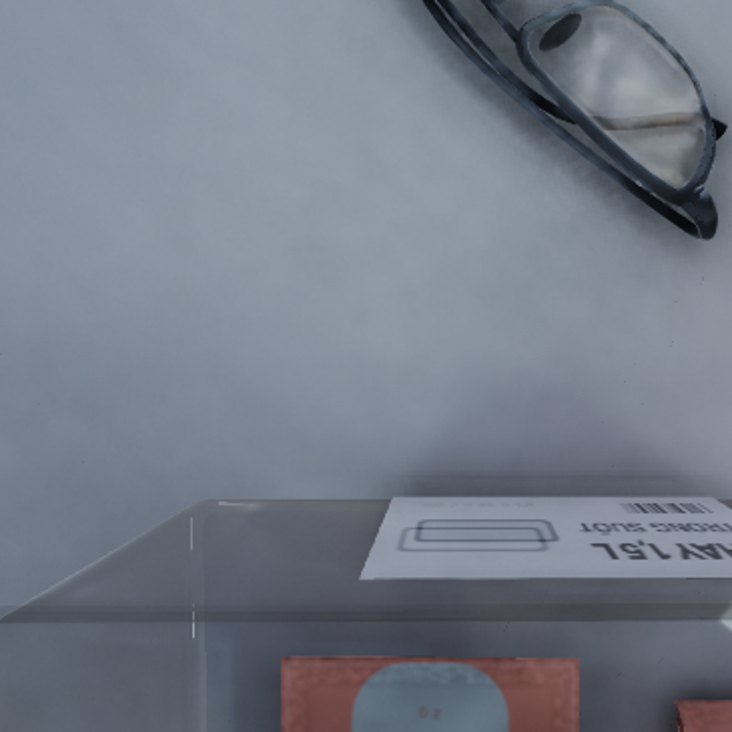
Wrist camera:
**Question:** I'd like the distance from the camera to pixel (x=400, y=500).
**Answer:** About 15.1 centimeters.

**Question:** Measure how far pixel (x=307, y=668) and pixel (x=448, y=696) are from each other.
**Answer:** Looks like 3.1 centimeters.

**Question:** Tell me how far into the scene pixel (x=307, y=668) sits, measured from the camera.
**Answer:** The depth is 13.2 centimeters.

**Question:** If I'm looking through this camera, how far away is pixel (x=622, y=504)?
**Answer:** Depth: 13.8 centimeters.

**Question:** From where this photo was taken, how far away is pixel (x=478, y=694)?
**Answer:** About 12.5 centimeters from the camera.

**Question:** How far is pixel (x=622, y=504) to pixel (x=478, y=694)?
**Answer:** Somewhere around 5.6 centimeters.

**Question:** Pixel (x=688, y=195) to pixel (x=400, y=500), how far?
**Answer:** Close to 10.4 centimeters.

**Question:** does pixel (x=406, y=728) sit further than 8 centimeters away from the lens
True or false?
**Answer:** True.

